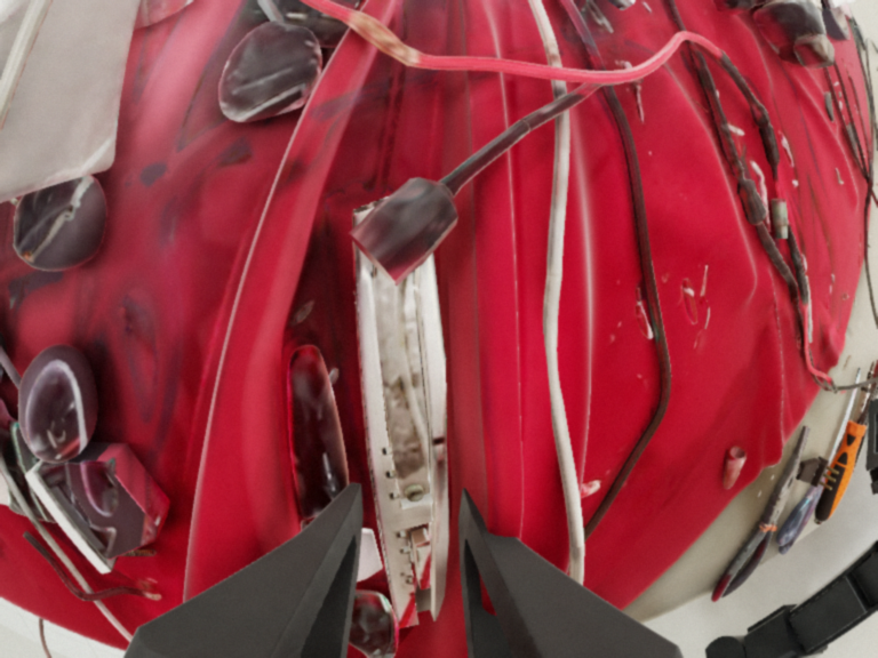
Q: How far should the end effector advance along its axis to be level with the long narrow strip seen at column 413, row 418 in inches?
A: Approximately 0.4 inches
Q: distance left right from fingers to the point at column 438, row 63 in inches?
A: 0.3 inches right
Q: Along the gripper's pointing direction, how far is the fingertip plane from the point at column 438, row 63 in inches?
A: Approximately 0.2 inches
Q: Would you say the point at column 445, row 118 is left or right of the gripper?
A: Right
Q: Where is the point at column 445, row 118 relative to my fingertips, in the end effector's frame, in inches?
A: 0.4 inches right; 4.1 inches up; 1.3 inches forward
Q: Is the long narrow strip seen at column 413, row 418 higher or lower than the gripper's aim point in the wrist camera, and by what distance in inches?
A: 0.9 inches up
